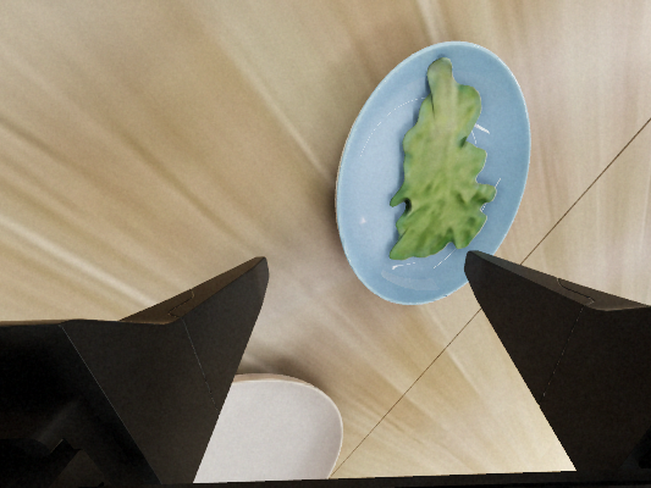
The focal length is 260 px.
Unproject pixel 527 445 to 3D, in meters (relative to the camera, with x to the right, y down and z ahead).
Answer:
(0.526, 0.523, 0.618)

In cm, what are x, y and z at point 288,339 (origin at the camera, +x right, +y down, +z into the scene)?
(-2.8, 8.1, 22.1)

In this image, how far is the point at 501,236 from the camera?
0.236 metres

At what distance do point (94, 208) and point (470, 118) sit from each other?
25.7 cm

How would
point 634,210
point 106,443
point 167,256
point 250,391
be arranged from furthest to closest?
point 634,210 → point 250,391 → point 167,256 → point 106,443

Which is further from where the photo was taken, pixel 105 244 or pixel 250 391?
pixel 250 391

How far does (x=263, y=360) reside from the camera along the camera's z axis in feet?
0.716

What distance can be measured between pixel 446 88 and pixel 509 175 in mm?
109

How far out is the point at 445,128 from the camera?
19.2 centimetres

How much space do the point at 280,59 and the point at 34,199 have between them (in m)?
0.142

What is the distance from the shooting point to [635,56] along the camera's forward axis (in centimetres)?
28.2

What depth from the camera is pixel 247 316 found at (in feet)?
0.314

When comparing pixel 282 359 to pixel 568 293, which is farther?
pixel 282 359

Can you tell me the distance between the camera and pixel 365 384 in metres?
0.280

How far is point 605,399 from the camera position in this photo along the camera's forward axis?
0.053m

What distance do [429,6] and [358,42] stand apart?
6.3cm

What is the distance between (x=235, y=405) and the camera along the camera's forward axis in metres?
0.217
